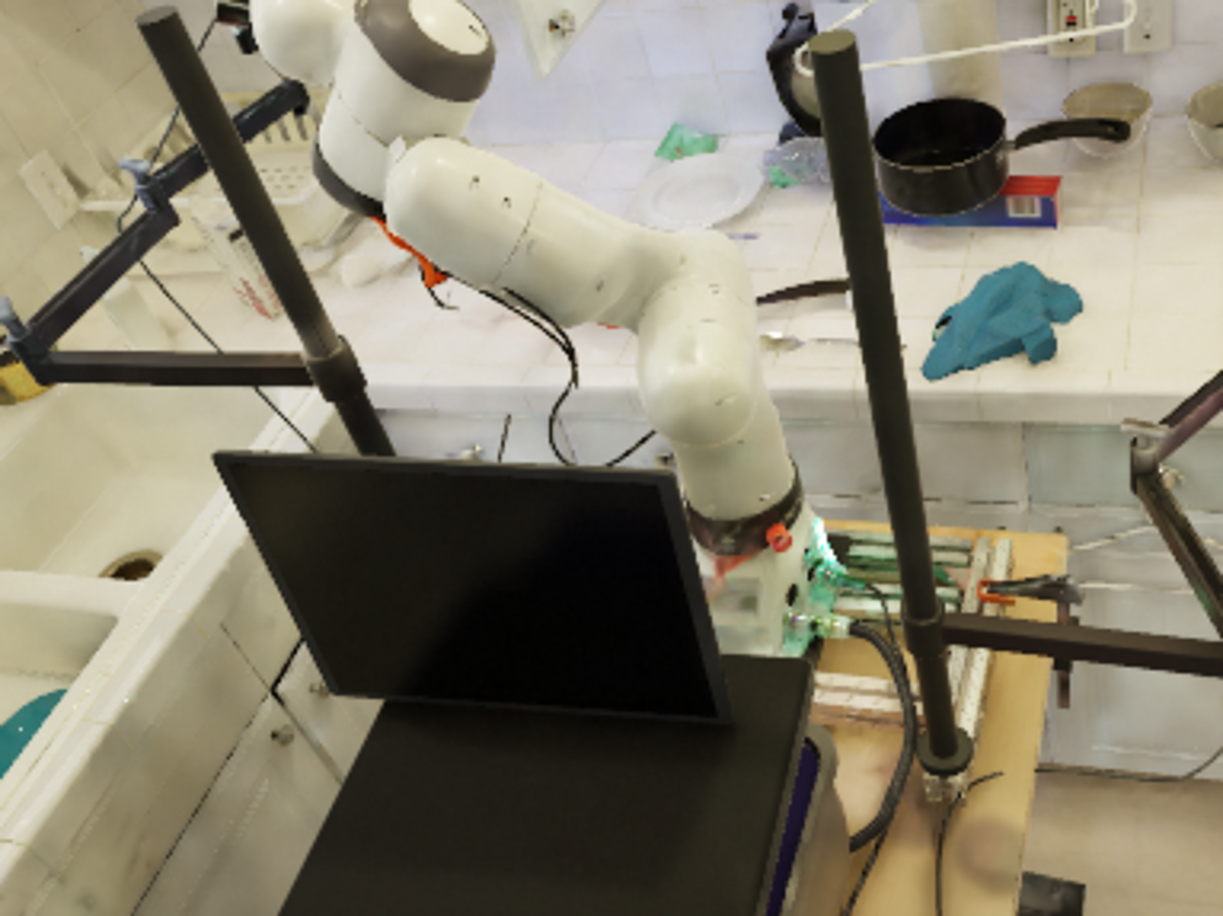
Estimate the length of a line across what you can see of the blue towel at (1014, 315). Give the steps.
Real span ~ 19.0 cm
Endpoints: (933, 328), (1082, 305)
Apparent span = sqrt((1082 - 933)**2 + (328 - 305)**2) = 151 px
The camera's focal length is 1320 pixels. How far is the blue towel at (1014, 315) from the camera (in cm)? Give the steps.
Distance = focal length * real span / apparent span = 1320 * 19.0 / 151 = 166.1 cm
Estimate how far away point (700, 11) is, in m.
2.04
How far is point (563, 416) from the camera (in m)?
1.85
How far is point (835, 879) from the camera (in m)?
1.15
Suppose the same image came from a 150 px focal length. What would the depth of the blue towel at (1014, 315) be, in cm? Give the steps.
Distance = focal length * real span / apparent span = 150 * 19.0 / 151 = 18.9 cm
